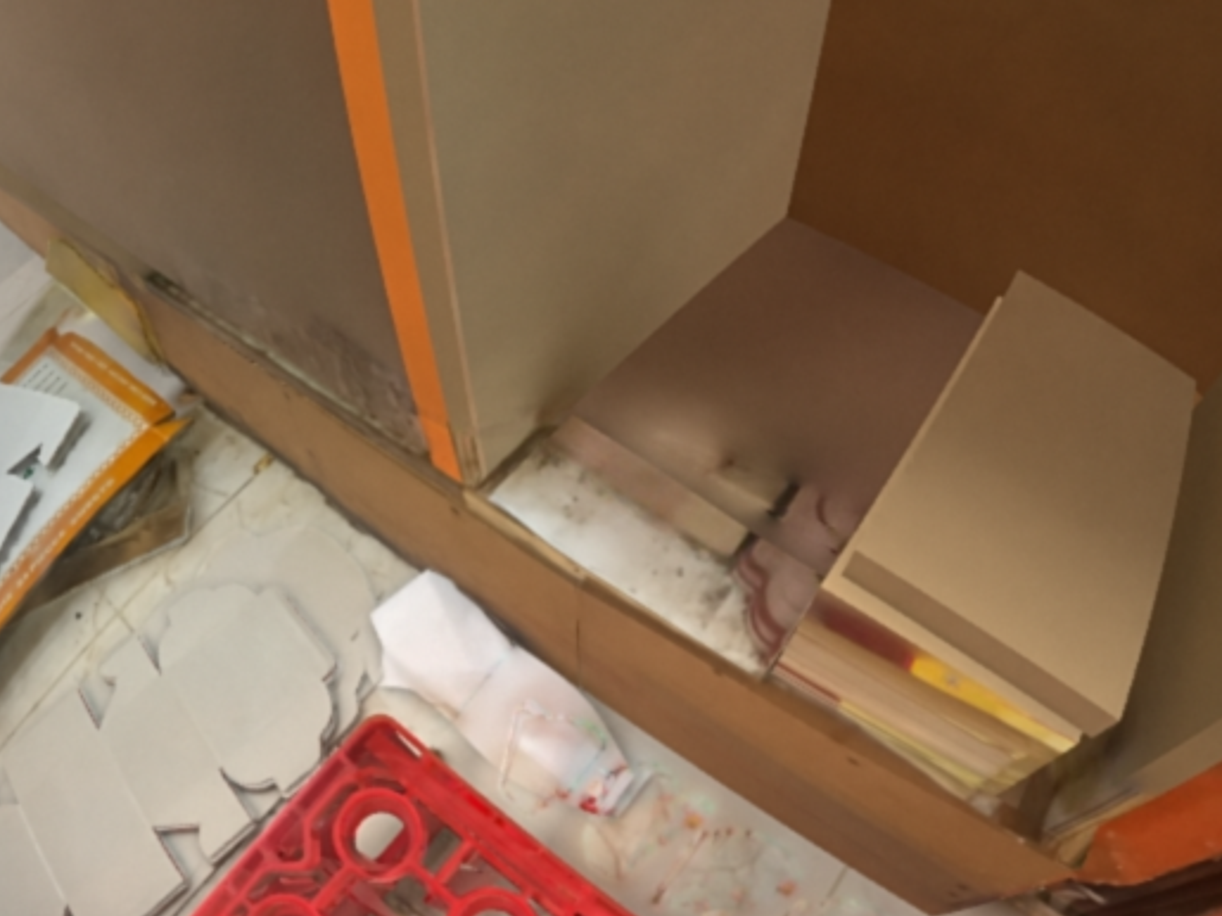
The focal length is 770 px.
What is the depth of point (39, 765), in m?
0.494
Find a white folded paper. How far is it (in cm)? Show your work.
Pixel: (433, 627)
Endpoints: (467, 739), (535, 658)
Size in the image = √((535 - 467)² + (739 - 658)²) = 106 px
Actual size ≈ 8.0 cm
Distance = focal length × actual size / size in the image = 770 × 8.0 / 106 = 58.1 cm
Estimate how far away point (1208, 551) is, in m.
0.309
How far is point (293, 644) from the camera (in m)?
0.569
